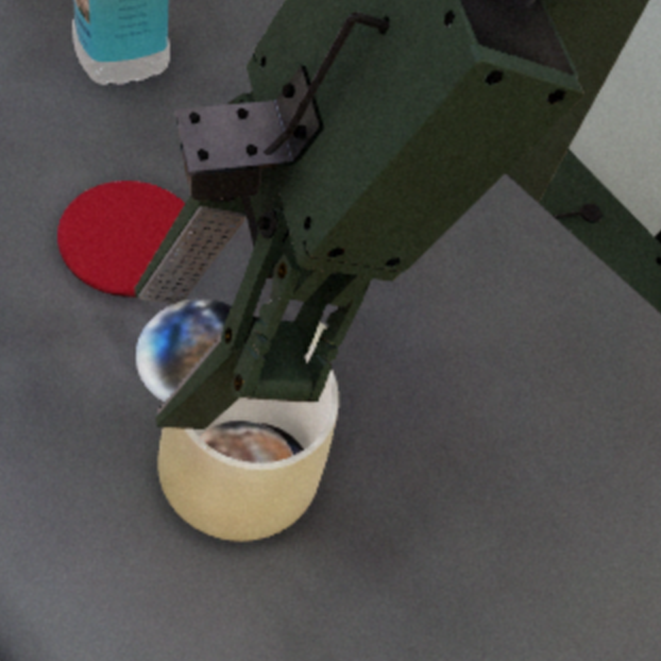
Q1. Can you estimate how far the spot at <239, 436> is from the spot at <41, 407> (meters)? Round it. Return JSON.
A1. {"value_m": 0.11}

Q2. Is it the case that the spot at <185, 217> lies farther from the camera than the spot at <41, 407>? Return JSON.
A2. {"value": false}

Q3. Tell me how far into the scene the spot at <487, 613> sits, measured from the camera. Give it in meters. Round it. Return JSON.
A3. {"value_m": 0.52}

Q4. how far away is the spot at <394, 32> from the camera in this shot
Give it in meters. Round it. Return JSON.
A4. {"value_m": 0.29}

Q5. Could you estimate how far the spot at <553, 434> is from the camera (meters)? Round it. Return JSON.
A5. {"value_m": 0.58}

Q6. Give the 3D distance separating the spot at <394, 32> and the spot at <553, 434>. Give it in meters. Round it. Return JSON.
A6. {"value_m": 0.35}

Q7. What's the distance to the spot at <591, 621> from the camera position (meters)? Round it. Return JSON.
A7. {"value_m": 0.52}

